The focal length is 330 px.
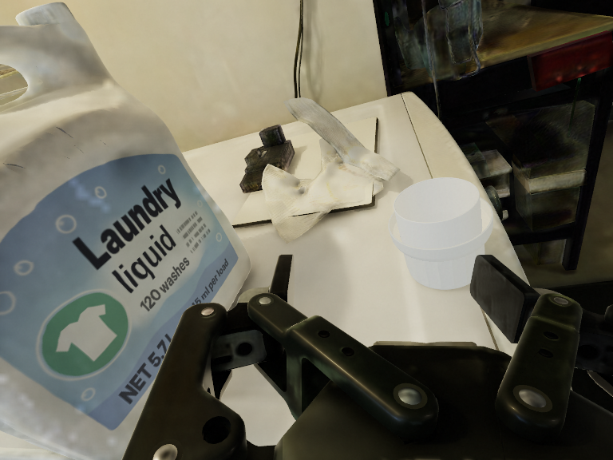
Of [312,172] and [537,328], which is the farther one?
[312,172]

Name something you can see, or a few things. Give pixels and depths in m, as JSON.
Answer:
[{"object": "black block", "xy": [285, 152], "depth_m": 0.515}, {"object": "white round container", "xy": [440, 239], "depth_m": 0.219}, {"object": "crumpled cloth", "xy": [279, 186], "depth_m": 0.423}]

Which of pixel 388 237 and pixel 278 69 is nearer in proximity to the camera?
pixel 388 237

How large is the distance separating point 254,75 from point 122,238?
0.709m

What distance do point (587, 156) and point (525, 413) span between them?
138.5cm

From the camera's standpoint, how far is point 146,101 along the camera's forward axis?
0.872 meters

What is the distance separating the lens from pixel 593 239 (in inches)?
57.33

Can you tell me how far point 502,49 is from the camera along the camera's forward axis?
98.0 cm

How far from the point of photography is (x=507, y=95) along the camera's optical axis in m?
1.270

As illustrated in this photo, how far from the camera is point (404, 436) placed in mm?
66

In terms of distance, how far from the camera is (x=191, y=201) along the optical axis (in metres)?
0.267

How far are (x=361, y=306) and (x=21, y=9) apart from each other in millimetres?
1063

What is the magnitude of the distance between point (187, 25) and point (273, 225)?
24.81 inches

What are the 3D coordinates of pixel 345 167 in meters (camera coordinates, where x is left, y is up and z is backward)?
(-0.053, 0.086, -0.446)

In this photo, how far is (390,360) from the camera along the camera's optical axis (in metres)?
0.088

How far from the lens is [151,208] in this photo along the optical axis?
231 mm

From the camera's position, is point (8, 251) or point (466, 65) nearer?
point (8, 251)

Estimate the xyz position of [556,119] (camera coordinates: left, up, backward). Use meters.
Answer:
(-0.830, 0.367, -1.081)
